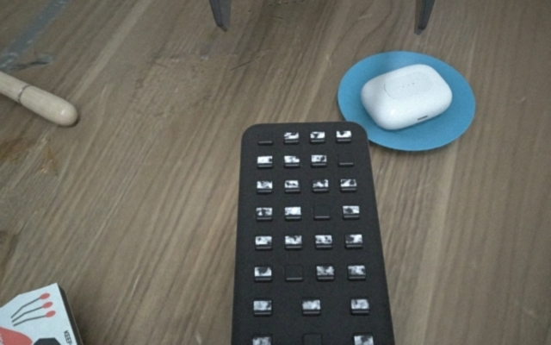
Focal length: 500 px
What's the distance to the black remote at (295,171) from the camera position? I need it in centimetres.
=> About 18.9 cm
What's the distance to point (140,302) from the camera position? I need it in centimetres.
=> About 29.0 cm
What's the distance to point (43,29) from the camera position? I need it in centimetres.
=> About 43.9 cm
What's the distance to point (128,211) from the camera position? I need it in centimetres.
=> About 32.6 cm
What's the distance to point (47,74) from the camera position? I need it in centimetres.
=> About 40.5 cm
What's the distance to point (343,285) from the camera position? I need it in centimetres.
=> About 16.3 cm
What's the camera depth reading for point (324,50)? I need it in centimetres.
=> About 40.6 cm
